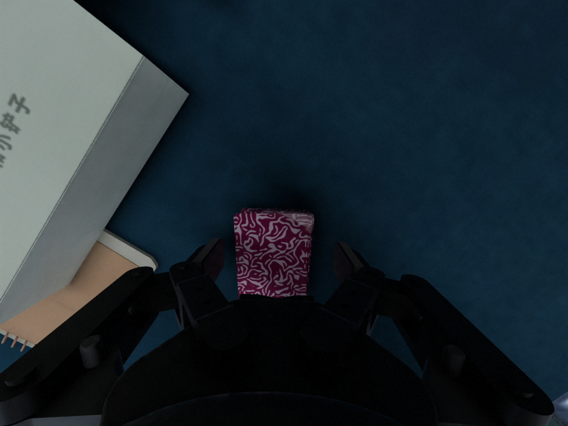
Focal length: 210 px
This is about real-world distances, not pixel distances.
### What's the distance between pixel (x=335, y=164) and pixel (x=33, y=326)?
31.4 centimetres

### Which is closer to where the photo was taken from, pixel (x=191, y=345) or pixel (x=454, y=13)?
pixel (x=191, y=345)

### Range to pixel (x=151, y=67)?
10.5 centimetres

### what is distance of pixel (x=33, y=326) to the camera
19.6 centimetres

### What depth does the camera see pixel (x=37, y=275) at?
13.8 centimetres

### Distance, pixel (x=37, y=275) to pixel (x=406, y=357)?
32.0 centimetres

